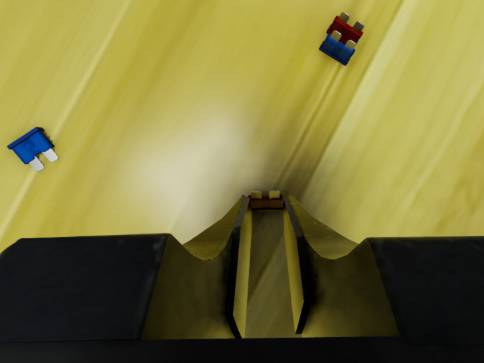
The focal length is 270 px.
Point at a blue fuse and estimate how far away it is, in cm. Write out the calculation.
Location: (34, 145)
Edge pixels: (21, 160), (50, 140)
Size in pixels = √((50 - 21)² + (160 - 140)²) = 35 px
Actual size ≈ 1.9 cm
Depth = focal length × actual size / size in pixels = 270 × 1.9 / 35 = 14.7 cm
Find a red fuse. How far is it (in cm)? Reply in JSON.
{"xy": [255, 197], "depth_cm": 14.2}
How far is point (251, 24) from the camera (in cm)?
16.3
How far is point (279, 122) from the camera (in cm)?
16.4
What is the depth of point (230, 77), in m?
0.16
